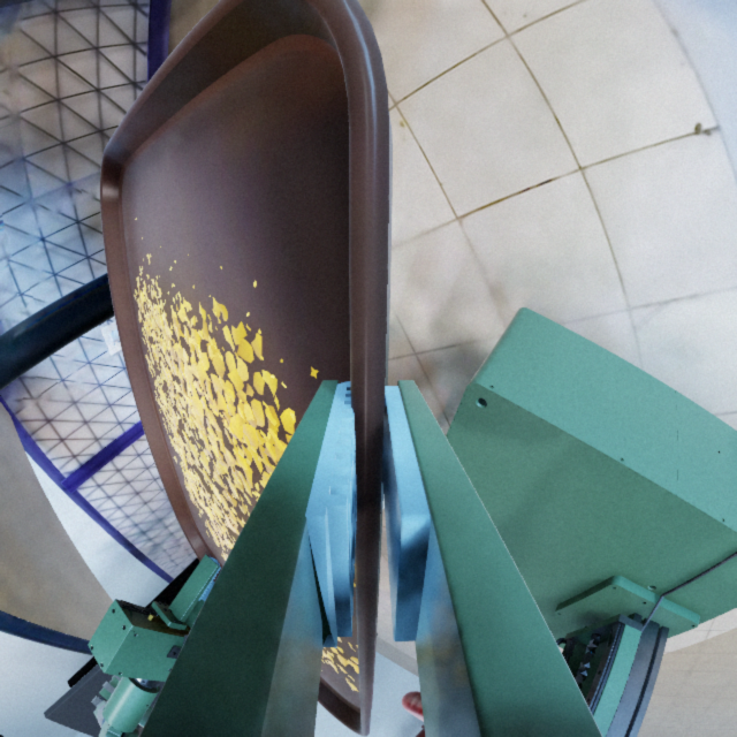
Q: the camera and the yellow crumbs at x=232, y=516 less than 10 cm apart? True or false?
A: false
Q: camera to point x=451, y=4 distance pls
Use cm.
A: Somewhere near 33.2 cm.
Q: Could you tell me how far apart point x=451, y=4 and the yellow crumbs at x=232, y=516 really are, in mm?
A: The distance is about 617 mm.
